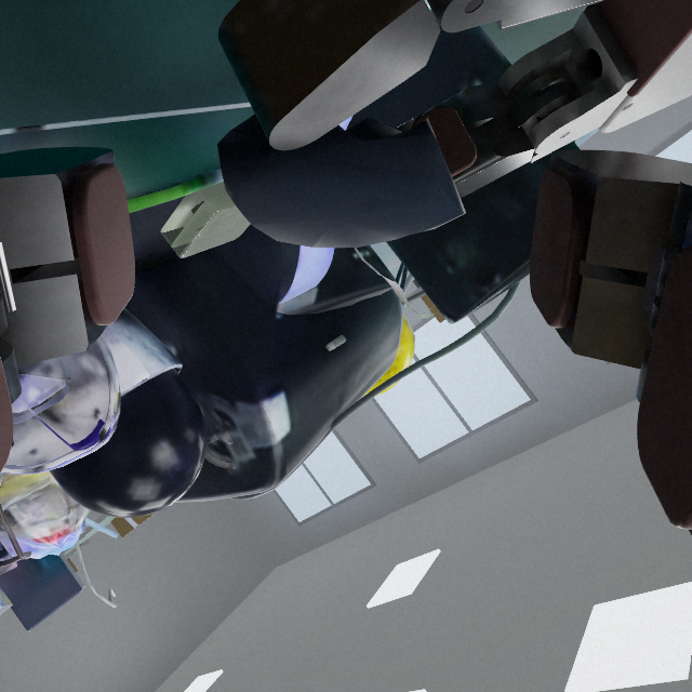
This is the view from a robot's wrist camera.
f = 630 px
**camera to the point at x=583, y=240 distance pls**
About 11.4 cm from the camera.

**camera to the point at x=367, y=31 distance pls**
About 14.4 cm from the camera.

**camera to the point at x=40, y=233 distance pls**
About 10.8 cm from the camera.

